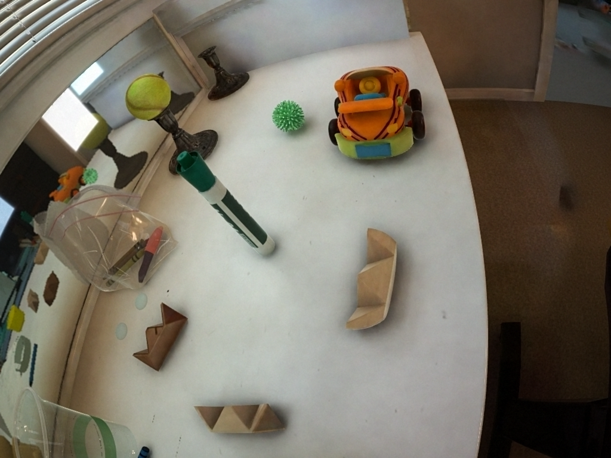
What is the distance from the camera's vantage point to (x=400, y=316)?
183 mm

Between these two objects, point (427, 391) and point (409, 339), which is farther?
point (409, 339)

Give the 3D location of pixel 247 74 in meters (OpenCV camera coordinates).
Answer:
(-0.116, -0.308, 0.494)

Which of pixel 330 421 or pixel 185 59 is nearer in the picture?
pixel 330 421

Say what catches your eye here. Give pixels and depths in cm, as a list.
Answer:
- dark candle holder (203, 138): 38.5 cm
- green marker (256, 240): 22.8 cm
- orange toy car (382, 104): 21.0 cm
- clear plastic bag (141, 240): 26.6 cm

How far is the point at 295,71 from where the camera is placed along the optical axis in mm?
434

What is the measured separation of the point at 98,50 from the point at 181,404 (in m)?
0.485

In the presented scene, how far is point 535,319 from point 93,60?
139.9 centimetres

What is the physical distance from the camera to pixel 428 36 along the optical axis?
1.174m

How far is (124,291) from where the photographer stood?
0.972ft

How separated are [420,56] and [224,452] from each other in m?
0.527

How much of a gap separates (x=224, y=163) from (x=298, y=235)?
0.171 m

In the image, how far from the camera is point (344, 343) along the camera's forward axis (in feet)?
0.613

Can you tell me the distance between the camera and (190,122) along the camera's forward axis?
0.472 meters

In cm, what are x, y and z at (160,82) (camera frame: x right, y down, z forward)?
(-18.5, -18.8, 29.4)

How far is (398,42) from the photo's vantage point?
1.281 feet

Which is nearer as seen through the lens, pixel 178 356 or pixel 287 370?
pixel 287 370

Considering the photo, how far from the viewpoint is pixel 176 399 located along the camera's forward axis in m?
0.201
